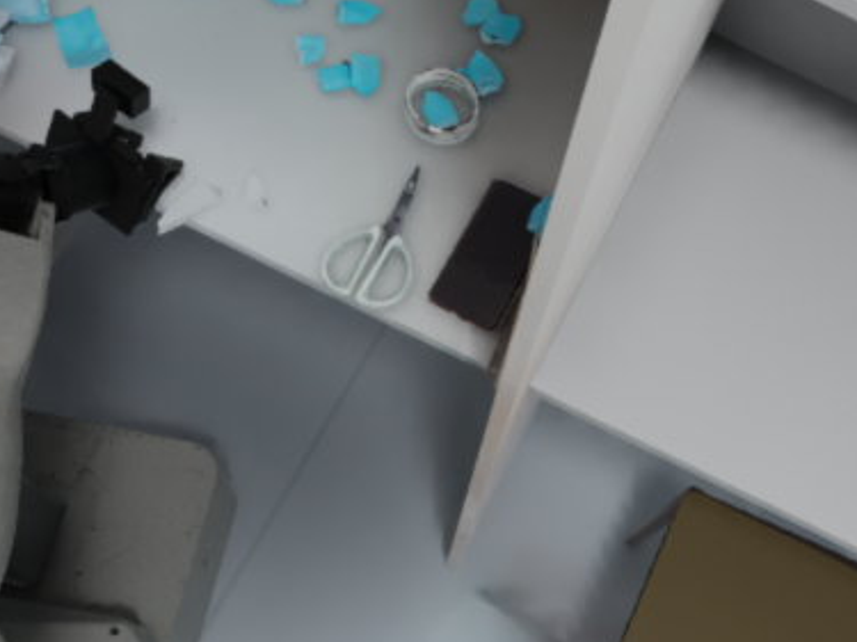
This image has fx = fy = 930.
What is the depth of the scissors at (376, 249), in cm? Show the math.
Actual size ≈ 7.8 cm
Opposite edges: (329, 249), (404, 249)
Size in pixels = 404 - 329 = 75 px
Distance from the camera = focal length · actual size / size in pixels = 930 · 7.8 / 75 = 96.7 cm
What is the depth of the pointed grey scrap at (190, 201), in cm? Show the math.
Actual size ≈ 6.5 cm
Opposite edges: (160, 219), (214, 187)
Size in pixels = √((214 - 160)² + (219 - 187)²) = 63 px
Distance from the camera = focal length · actual size / size in pixels = 930 · 6.5 / 63 = 96.0 cm
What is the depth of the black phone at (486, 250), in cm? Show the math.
Actual size ≈ 8.1 cm
Opposite edges: (461, 237), (527, 272)
Size in pixels = √((527 - 461)² + (272 - 237)²) = 75 px
Distance from the camera = focal length · actual size / size in pixels = 930 · 8.1 / 75 = 100.4 cm
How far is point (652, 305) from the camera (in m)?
1.02
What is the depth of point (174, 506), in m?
1.34
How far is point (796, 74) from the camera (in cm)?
115.5
